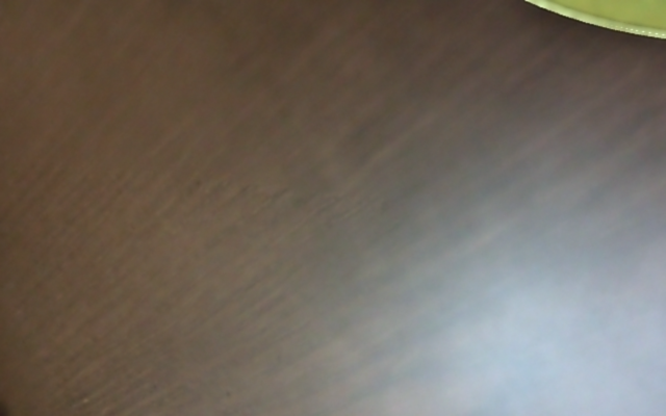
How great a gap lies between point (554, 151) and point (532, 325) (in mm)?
47

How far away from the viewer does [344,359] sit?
216mm

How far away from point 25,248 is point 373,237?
13.6 cm

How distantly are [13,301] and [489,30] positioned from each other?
0.20 m

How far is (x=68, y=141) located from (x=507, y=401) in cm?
15.6

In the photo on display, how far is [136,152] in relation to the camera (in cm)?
22.1

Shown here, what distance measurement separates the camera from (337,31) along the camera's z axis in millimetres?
180

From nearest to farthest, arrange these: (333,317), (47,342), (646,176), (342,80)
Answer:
(646,176)
(342,80)
(333,317)
(47,342)

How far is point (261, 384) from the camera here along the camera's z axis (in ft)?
0.77

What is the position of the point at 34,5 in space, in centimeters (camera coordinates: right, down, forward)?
(-9.0, -6.1, 21.7)

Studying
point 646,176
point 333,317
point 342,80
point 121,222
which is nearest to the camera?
point 646,176

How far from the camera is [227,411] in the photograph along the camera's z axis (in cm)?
24.5

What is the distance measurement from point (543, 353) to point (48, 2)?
174 millimetres

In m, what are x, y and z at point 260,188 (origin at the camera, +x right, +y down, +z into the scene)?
(-0.021, -0.006, 0.207)

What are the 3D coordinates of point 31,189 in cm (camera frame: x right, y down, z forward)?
(-10.3, -0.6, 24.6)

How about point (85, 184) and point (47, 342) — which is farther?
point (47, 342)

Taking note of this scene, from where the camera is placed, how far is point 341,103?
0.613ft

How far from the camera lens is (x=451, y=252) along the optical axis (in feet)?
0.62

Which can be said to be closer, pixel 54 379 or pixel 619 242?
pixel 619 242

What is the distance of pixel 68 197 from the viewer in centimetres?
24.0

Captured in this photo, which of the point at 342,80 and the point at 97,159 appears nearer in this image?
the point at 342,80

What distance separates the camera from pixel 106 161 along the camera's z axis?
227 millimetres
